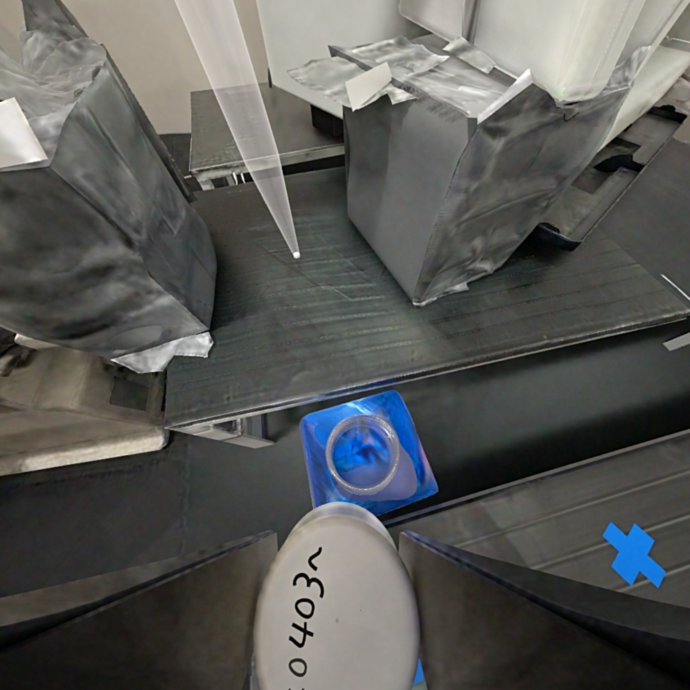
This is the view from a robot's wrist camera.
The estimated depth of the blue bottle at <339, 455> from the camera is 0.157 m.
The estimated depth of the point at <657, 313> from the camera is 0.178 m.
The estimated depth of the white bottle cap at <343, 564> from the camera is 0.059 m.
